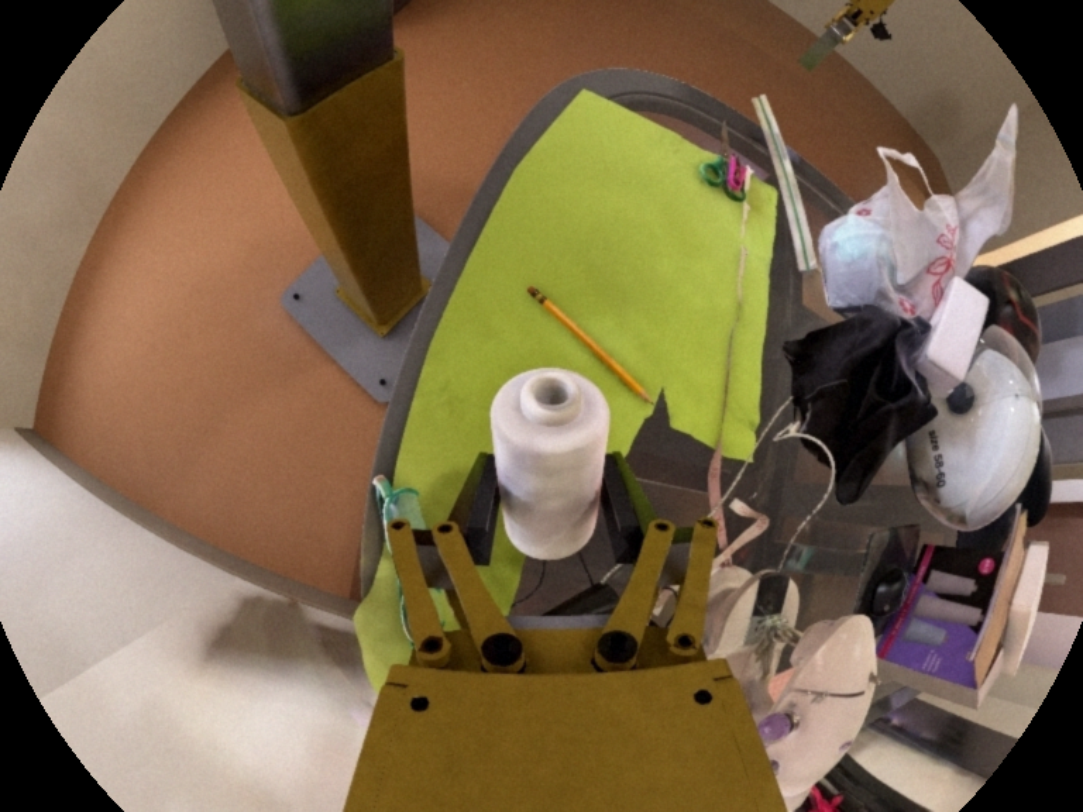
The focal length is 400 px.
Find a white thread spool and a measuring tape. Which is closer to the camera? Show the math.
White thread spool: at (549, 506), depth ≈ 17.6 cm
Measuring tape: at (739, 509), depth ≈ 34.0 cm
Comparison: 17.6 < 34.0
Closer: white thread spool
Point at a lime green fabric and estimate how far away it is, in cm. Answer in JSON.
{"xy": [666, 288], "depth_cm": 35.7}
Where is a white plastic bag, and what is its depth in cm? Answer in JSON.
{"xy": [896, 268], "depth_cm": 34.8}
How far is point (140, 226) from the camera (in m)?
0.81
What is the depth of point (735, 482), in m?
0.34
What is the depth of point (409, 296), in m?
0.96
